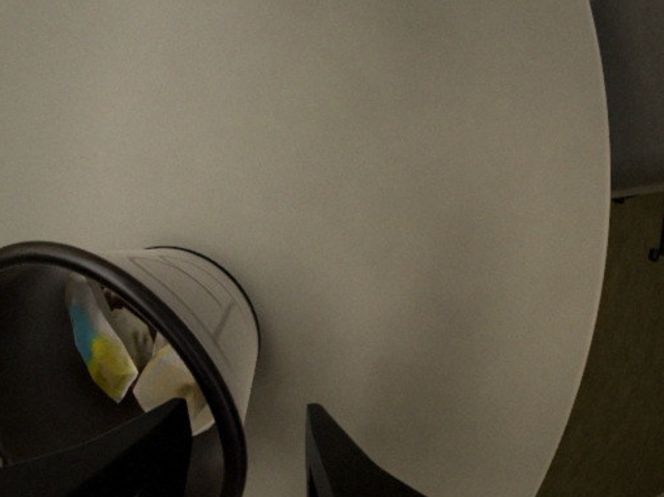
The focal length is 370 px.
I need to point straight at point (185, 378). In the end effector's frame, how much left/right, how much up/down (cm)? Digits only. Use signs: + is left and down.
[+2.5, +1.5]
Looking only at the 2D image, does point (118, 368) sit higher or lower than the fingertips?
higher
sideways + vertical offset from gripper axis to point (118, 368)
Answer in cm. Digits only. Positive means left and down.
[+4.9, +1.1]
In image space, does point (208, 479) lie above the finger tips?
no
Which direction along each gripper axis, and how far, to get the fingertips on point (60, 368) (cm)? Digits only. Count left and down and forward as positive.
[+8.4, +2.4, +4.4]
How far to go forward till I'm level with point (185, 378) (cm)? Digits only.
3.7
